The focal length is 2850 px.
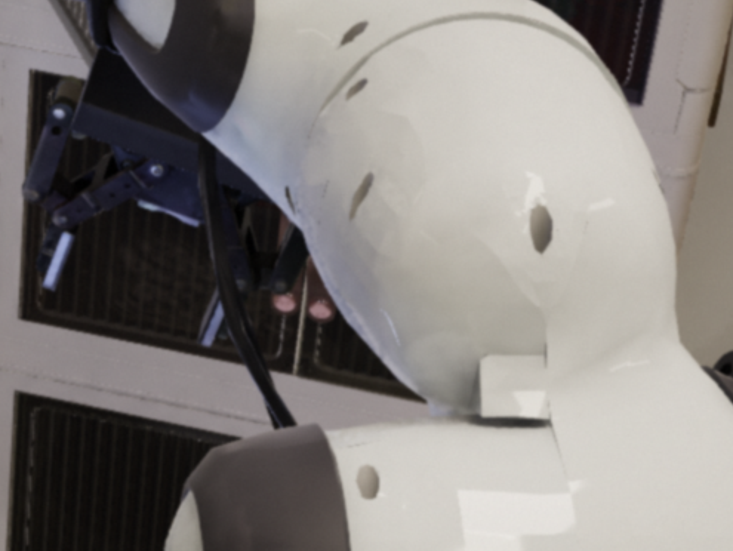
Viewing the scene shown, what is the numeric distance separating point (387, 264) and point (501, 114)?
0.182 ft

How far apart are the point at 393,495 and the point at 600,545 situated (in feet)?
0.192

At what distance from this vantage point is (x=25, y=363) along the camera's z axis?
199.0 cm

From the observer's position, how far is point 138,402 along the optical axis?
1.989m

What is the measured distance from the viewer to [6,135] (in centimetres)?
188.1

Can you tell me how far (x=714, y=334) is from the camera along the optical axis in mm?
2370

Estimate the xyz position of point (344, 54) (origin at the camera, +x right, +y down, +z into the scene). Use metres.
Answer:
(-0.007, -0.070, 0.902)

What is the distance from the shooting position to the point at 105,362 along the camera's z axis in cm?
197.6

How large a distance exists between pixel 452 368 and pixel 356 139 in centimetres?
8.2

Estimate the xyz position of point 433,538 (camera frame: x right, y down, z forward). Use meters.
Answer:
(0.018, 0.072, 0.779)

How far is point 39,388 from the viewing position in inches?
78.68

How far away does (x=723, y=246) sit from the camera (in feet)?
7.607

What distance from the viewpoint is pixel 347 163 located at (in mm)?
858

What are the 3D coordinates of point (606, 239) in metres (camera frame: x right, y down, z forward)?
(0.068, -0.010, 0.813)

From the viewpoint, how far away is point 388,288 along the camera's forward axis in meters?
0.821
